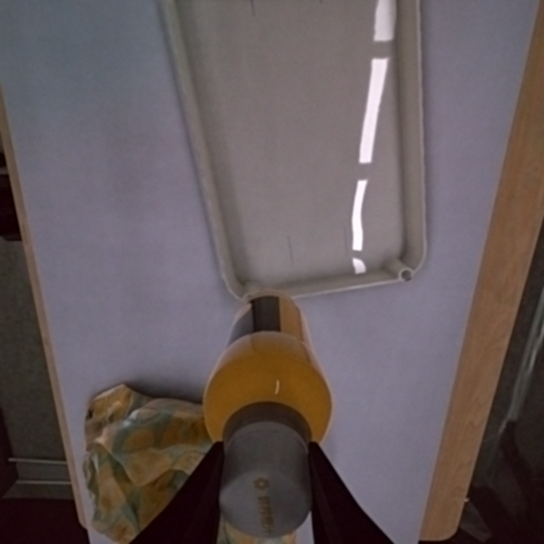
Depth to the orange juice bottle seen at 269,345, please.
approximately 13.0 centimeters
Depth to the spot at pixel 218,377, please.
approximately 12.4 centimeters
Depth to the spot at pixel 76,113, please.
approximately 28.4 centimeters
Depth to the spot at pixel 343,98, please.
approximately 27.2 centimeters
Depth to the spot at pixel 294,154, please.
approximately 28.5 centimeters
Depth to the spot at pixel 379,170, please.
approximately 28.9 centimeters
